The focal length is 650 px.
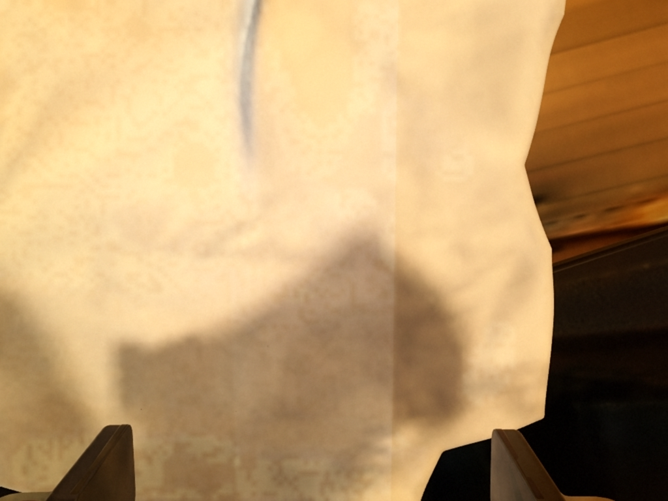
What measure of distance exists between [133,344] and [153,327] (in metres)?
0.015

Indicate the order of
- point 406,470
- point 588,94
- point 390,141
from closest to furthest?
point 390,141 < point 406,470 < point 588,94

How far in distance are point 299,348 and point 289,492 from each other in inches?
2.97

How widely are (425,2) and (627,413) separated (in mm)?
499

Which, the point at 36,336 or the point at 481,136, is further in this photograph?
the point at 36,336

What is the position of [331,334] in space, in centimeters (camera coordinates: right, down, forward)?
(-0.1, 4.0, 31.2)

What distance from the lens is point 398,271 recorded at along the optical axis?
0.997ft

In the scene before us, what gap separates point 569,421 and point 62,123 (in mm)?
536

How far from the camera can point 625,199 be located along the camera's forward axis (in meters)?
1.026

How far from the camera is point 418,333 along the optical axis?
309 millimetres

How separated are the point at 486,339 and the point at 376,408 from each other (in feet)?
0.206

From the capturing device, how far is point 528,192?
30.5 centimetres

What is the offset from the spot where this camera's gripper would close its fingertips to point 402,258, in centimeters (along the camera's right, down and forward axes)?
(3.7, -4.7, 13.2)

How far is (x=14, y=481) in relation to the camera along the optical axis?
13.62 inches

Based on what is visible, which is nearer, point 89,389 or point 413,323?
point 413,323

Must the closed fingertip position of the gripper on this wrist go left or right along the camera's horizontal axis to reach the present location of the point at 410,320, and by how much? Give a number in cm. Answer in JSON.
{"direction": "right", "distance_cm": 4.1}

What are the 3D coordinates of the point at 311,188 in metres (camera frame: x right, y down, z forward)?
(-0.010, -0.029, 0.302)

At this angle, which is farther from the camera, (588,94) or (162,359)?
(588,94)

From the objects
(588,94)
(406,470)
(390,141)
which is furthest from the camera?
(588,94)

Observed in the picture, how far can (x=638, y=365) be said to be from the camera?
620 millimetres

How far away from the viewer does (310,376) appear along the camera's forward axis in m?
0.318

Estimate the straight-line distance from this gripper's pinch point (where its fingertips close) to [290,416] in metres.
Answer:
0.156

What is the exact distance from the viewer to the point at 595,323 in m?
0.617

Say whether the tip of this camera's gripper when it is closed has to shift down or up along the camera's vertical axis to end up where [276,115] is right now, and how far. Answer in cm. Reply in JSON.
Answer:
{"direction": "up", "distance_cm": 11.1}

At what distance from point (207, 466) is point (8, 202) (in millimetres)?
165

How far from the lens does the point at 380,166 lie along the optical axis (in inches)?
11.70

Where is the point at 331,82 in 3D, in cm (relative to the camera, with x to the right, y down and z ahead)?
(-0.1, -7.5, 29.1)
